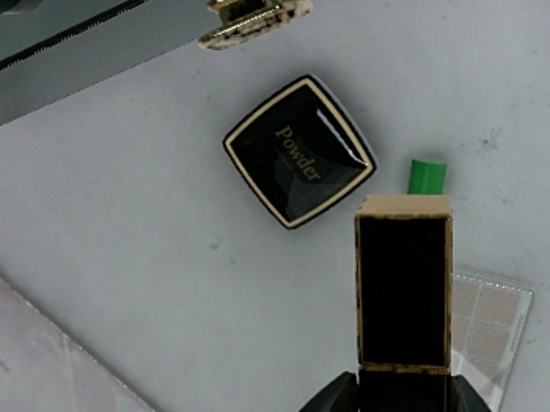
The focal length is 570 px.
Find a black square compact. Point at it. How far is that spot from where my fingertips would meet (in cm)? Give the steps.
Where the fingertips would meet: at (404, 367), depth ≈ 13.9 cm
Black square compact: at (278, 150), depth ≈ 30.3 cm
Forward = object depth - fingertip depth = 30.3 - 13.9 = 16.4 cm
Right of the fingertips ≈ -5.1 cm
Down from the fingertips ≈ -6.9 cm
Distance = √(forward² + right² + down²) = √(16.4² + (-5.1)² + (-6.9)²) = 18.5 cm
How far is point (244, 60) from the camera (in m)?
0.32
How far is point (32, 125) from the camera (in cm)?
34.9
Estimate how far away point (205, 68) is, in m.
0.32
